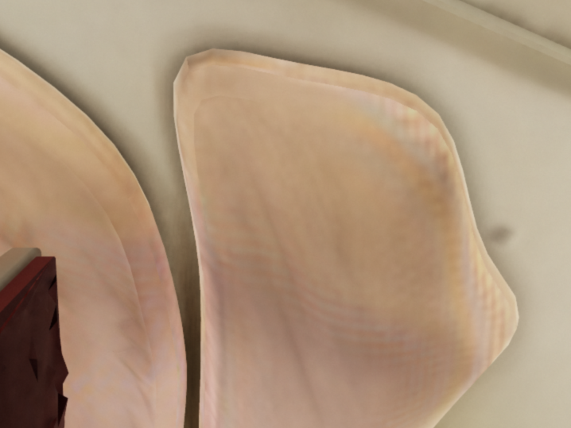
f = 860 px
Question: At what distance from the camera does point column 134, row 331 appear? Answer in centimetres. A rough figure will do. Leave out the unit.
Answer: 15

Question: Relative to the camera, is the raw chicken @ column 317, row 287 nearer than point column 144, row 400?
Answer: yes

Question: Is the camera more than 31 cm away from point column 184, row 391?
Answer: no

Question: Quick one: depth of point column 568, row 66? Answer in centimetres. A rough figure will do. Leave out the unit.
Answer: 13

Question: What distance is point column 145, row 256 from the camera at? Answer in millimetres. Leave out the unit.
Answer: 140

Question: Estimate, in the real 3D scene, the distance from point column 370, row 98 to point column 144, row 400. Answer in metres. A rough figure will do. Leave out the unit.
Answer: 0.07

